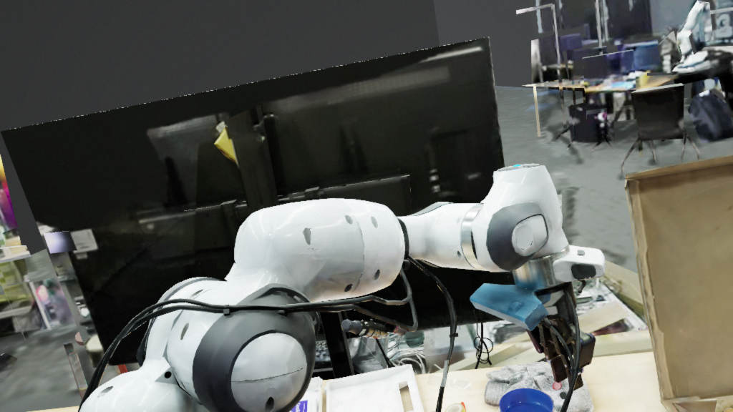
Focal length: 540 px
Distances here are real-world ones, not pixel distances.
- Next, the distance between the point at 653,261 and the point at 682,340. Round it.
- Approx. 16 centimeters.
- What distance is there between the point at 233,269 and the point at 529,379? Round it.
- Approx. 85 centimeters.
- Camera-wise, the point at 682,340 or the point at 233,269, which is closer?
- The point at 233,269.
